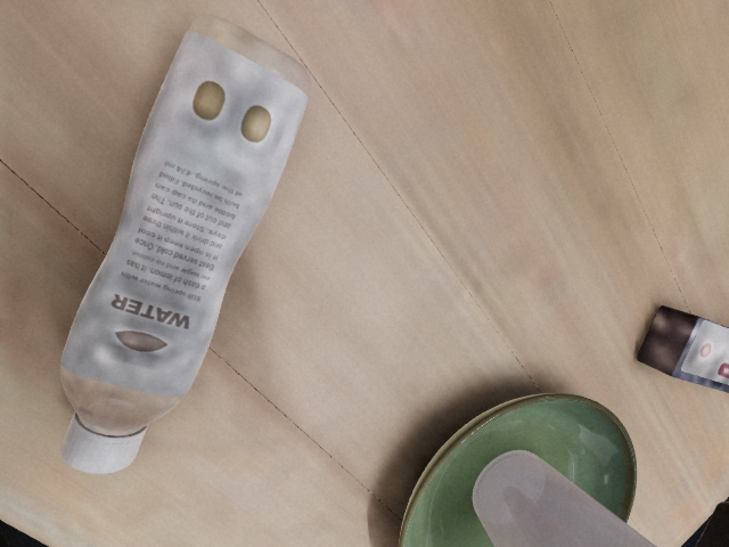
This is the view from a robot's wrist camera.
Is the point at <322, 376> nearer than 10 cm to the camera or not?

No

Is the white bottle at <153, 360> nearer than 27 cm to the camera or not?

Yes

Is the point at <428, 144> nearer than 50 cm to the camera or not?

Yes

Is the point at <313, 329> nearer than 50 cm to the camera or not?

Yes

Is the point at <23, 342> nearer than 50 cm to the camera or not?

Yes

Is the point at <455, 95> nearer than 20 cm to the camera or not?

No

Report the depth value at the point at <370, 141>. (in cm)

25.0

